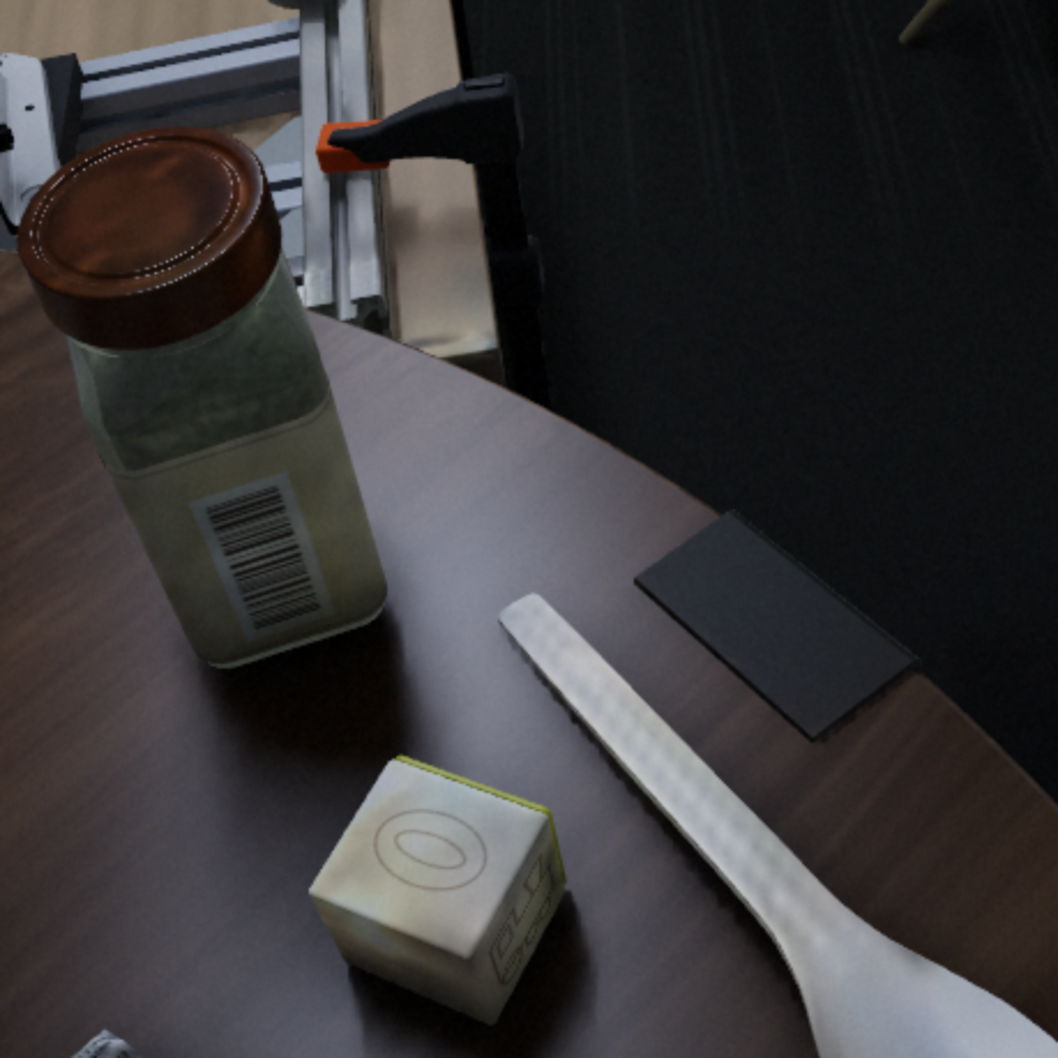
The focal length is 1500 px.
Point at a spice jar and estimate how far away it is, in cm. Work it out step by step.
Pixel: (263, 512)
Edge pixels: (124, 507), (342, 429)
Span in the image = sqrt((342 - 124)**2 + (507 - 429)**2) = 232 px
Real span ~ 4.2 cm
Depth = focal length * real span / span in the image = 1500 * 4.2 / 232 = 27.2 cm
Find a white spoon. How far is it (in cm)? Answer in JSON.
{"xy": [950, 1049], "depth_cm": 24.0}
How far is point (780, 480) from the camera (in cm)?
159.4
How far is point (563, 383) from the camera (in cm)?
174.4
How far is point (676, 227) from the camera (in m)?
1.87
